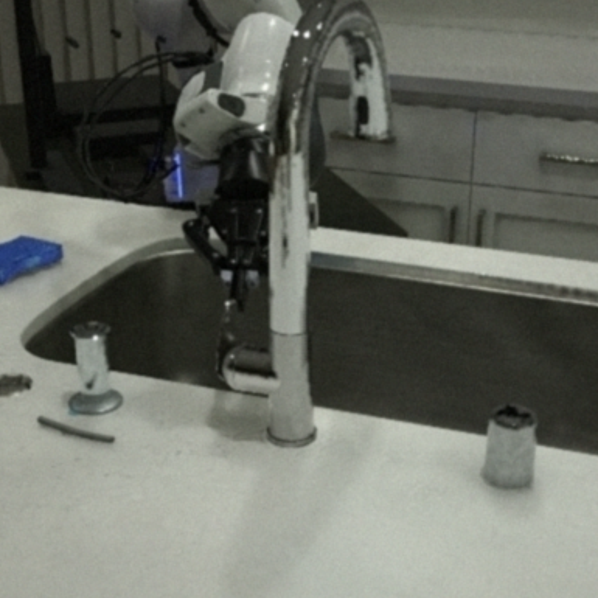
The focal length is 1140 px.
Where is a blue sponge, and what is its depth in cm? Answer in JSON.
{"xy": [33, 253], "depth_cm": 142.5}
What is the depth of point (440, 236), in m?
2.705
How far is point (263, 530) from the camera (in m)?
0.936
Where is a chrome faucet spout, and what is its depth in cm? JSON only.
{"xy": [286, 305], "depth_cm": 100.1}
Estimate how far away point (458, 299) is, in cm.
148.1
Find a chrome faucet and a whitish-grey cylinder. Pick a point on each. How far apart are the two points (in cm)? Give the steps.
Chrome faucet: at (295, 406), depth: about 104.3 cm
Whitish-grey cylinder: at (505, 448), depth: about 98.0 cm
Difference across the image: about 18.7 cm
Depth difference = 104.3 - 98.0 = 6.3 cm
Distance = sqrt(difference across the image^2 + depth difference^2) = sqrt(18.7^2 + 6.3^2) = 19.7 cm
